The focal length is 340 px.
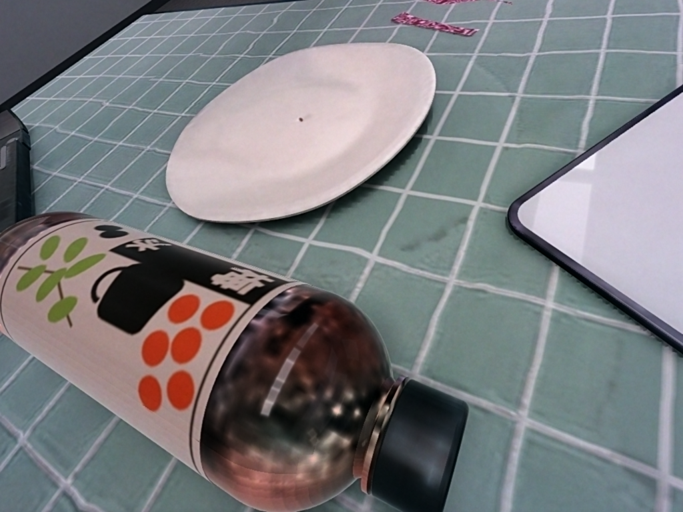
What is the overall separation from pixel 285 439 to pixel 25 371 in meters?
0.184

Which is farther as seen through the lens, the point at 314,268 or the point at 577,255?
the point at 314,268

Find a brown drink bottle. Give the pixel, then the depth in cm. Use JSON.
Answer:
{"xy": [99, 298], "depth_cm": 10.5}

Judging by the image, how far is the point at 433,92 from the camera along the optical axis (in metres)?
0.206

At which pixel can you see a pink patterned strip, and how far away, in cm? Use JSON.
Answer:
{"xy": [408, 19], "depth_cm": 30.5}

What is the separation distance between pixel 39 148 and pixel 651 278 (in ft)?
1.543

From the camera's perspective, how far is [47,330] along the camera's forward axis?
0.364 ft

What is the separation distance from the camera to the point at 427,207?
7.05 inches

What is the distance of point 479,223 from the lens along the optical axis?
0.166 m

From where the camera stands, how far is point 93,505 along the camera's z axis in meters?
0.132

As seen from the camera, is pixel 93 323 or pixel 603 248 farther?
pixel 603 248

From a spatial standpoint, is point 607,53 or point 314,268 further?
point 607,53

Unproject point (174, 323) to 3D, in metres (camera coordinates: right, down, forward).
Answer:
(-0.045, 0.018, 0.093)

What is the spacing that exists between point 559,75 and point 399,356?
205 millimetres

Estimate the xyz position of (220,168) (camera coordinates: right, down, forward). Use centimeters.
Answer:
(-8.4, -6.1, 23.9)

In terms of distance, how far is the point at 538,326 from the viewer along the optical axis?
131 mm

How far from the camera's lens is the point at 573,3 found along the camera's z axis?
0.256 metres

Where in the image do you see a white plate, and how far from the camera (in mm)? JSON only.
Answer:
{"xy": [275, 136], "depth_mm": 246}

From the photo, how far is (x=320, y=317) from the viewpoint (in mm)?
90

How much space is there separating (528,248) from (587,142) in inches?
3.06
